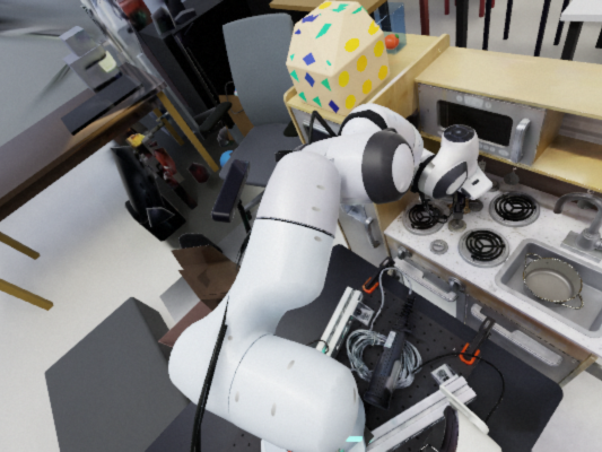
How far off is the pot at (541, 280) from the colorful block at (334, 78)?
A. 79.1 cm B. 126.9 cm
A

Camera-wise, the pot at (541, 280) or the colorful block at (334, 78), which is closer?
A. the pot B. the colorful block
B

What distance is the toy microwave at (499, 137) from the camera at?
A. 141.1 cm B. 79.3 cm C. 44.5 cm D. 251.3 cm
B

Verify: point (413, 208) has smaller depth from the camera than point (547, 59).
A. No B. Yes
A

